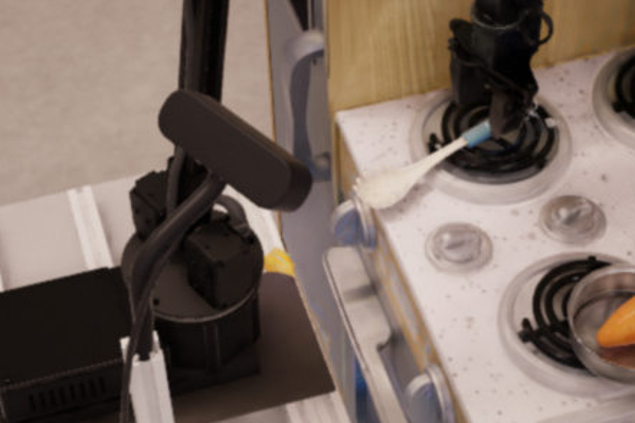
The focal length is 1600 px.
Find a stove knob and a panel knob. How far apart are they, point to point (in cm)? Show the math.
Stove knob: pixel (570, 220), depth ≈ 126.7 cm
Panel knob: pixel (422, 389), depth ≈ 122.8 cm
Difference across the image ≈ 17.7 cm
Depth difference = 126.7 - 122.8 = 3.9 cm
Total distance = sqrt(difference across the image^2 + depth difference^2) = sqrt(17.7^2 + 3.9^2) = 18.1 cm
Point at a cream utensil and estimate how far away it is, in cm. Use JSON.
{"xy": [376, 192], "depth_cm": 130.4}
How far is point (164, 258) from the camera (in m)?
0.812
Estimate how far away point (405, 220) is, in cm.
128.9
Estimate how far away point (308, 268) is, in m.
1.801
